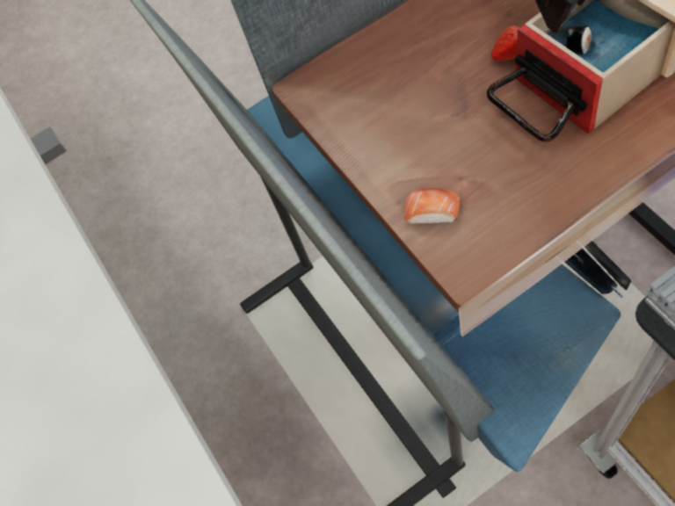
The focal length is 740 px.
**Question:** How far apart, point to point, are point (293, 258) and the black drawer handle located at (547, 62)?
**Answer:** 91.4 cm

**Question:** Would you say point (293, 258) or the black drawer handle located at (547, 62) is farther from the camera?
**Answer:** Point (293, 258)

**Question:** Find the difference in distance from the camera, point (139, 202) versus point (554, 134).
**Answer:** 97.6 cm

**Question:** Which is the more distant of point (326, 169) and point (128, 400)?
**Answer:** Point (326, 169)

